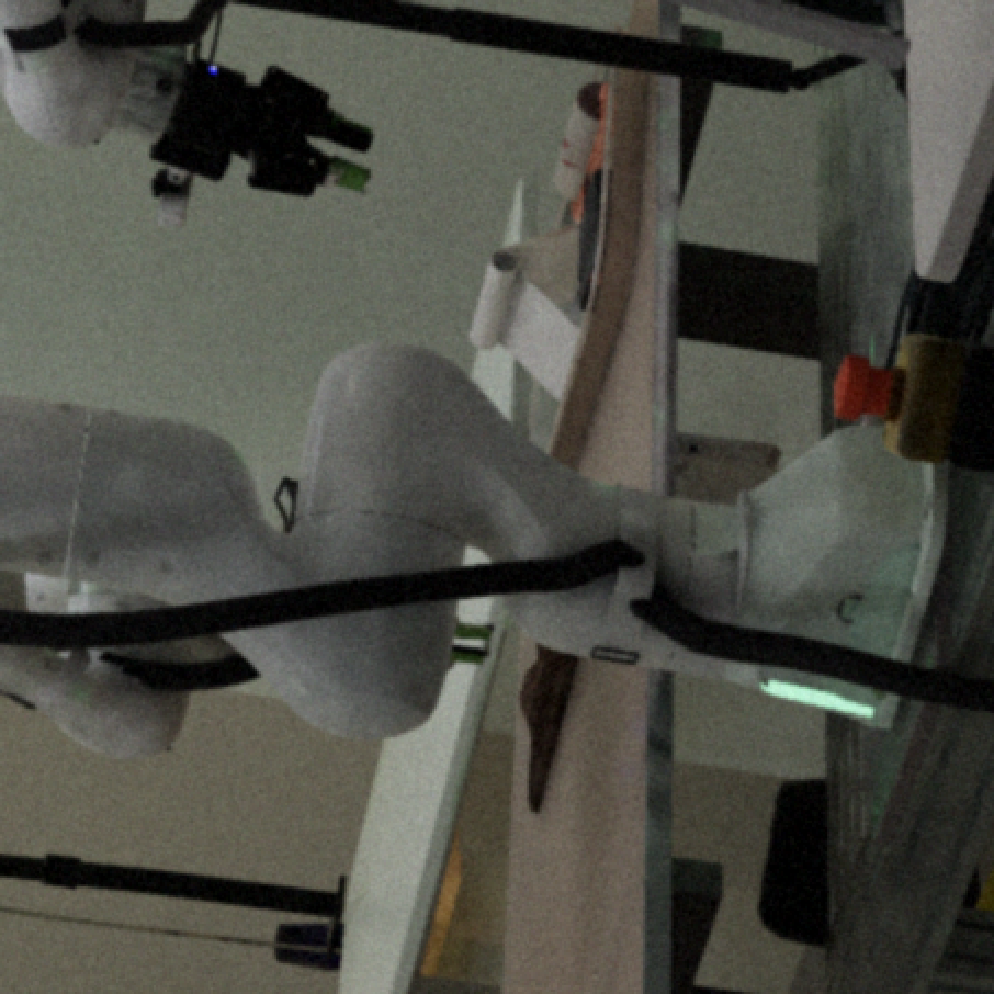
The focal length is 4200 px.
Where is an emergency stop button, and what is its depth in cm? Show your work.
Location: (922, 413)
Edges: (910, 460), (932, 336)
Span in pixels = √((932 − 910)² + (460 − 336)²) = 126 px
Real span ≈ 7.5 cm
Distance from the camera = focal length × real span / span in pixels = 4200 × 7.5 / 126 = 250.0 cm
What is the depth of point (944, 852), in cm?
270.6
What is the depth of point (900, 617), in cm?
262.8
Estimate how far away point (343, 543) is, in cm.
261.5
